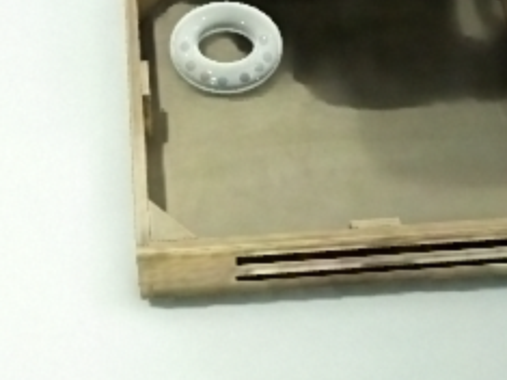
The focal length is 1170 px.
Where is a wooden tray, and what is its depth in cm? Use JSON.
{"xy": [434, 48], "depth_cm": 88.5}
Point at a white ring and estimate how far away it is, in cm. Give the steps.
Pixel: (195, 70)
Edge pixels: (170, 47), (282, 47)
Apparent span = 282 − 170 = 112 px
Actual span ≈ 8.2 cm
Distance from the camera = focal length × actual span / apparent span = 1170 × 8.2 / 112 = 85.7 cm
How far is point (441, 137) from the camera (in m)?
0.830
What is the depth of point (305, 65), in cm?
87.9
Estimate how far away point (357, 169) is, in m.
0.815
